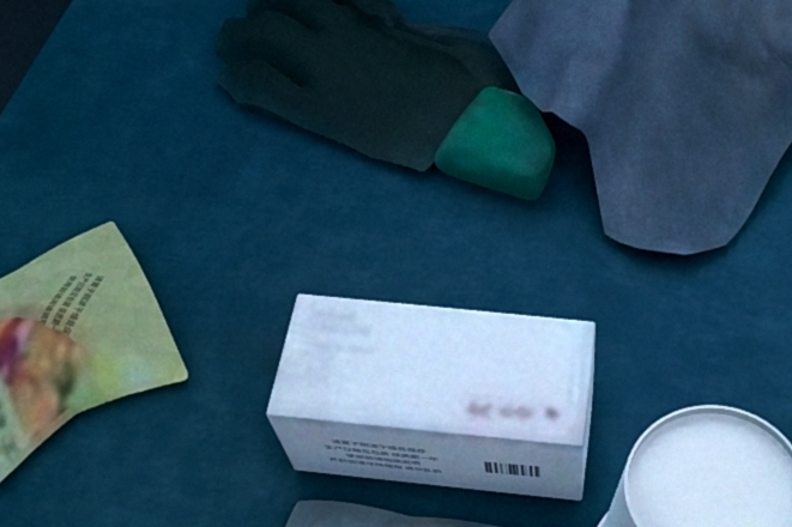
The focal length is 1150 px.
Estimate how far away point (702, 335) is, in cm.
53.6
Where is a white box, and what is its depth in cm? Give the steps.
Pixel: (518, 421)
Edges: (275, 378), (590, 411)
Apparent span = √((590 - 275)² + (411 - 378)²) = 317 px
Real span ≈ 13.1 cm
Depth = focal length × real span / apparent span = 1150 × 13.1 / 317 = 47.5 cm
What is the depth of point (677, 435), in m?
0.38
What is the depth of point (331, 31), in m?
0.62
